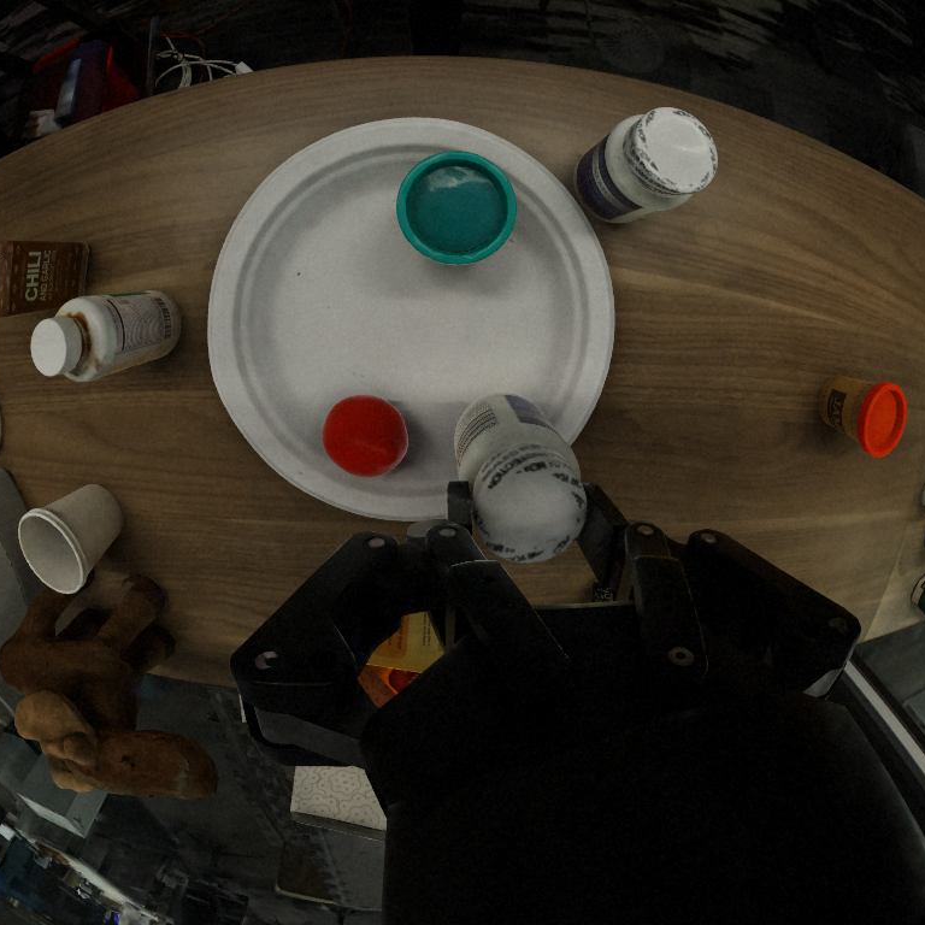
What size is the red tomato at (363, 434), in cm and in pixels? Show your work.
True size ~ 4.4 cm
Edges: (334, 405), (395, 466)
Apparent size = sqrt((395 - 334)**2 + (466 - 405)**2) = 86 px
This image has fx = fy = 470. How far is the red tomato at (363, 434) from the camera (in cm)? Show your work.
Depth = focal length * true size / apparent size = 470 * 4.4 / 86 = 24.0 cm
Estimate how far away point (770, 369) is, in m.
0.261
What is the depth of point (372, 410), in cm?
23.1
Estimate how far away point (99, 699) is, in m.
0.205
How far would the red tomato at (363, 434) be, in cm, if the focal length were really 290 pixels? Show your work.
Depth = focal length * true size / apparent size = 290 * 4.4 / 86 = 14.8 cm
